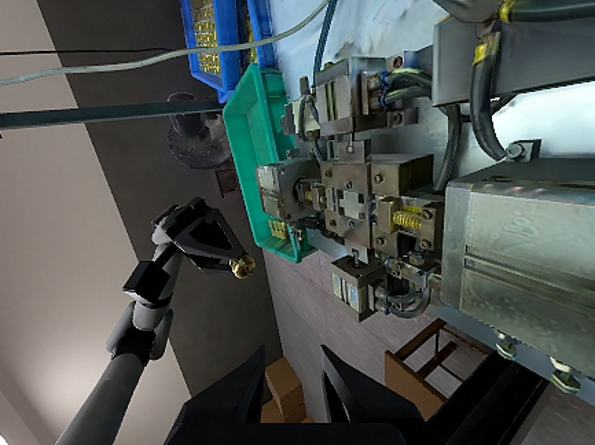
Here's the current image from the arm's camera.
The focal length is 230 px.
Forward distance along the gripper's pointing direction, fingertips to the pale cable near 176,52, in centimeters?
20.1 cm.
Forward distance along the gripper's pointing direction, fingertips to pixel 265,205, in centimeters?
29.8 cm.
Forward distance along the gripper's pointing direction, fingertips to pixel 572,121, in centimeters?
2.4 cm.
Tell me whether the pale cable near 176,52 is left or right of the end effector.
Left.
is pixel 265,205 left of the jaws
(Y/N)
Y.
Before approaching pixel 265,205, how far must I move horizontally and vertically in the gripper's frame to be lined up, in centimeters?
4.2 cm to the left, then 7.3 cm up.
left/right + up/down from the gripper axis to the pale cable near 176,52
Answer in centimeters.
15.4 cm to the left, then 29.0 cm up.
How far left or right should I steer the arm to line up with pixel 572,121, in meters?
0.188 m to the right.
